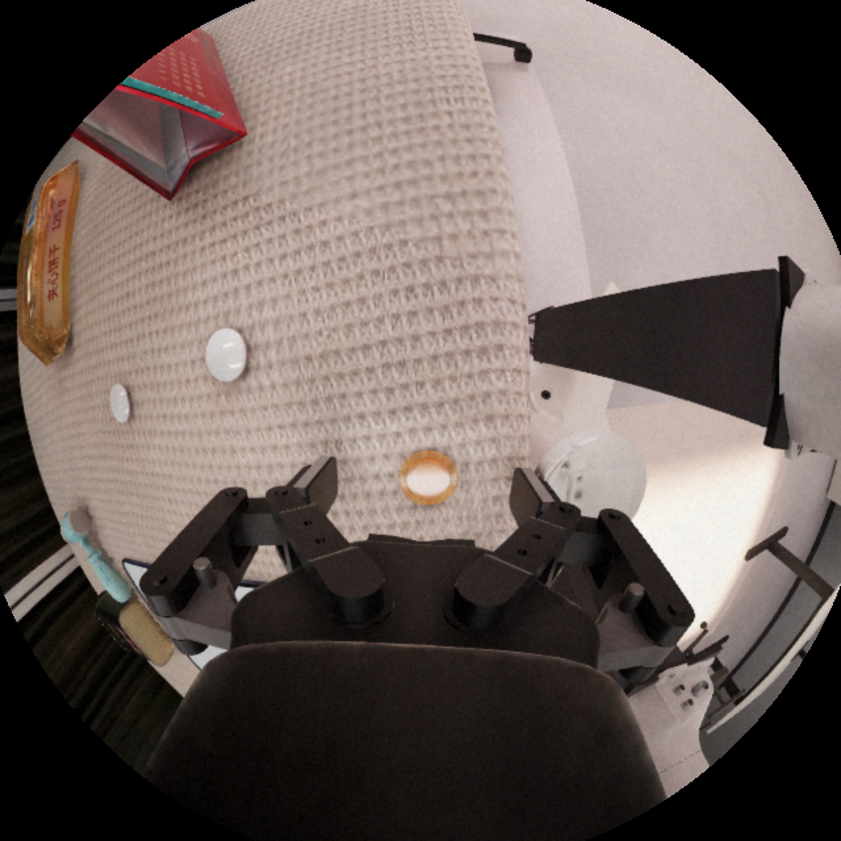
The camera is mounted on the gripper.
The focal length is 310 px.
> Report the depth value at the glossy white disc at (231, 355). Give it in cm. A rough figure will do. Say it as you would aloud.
Fourteen centimetres.
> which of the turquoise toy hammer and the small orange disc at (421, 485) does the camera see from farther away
The turquoise toy hammer.
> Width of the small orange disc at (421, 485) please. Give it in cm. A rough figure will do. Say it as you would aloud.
Three centimetres.
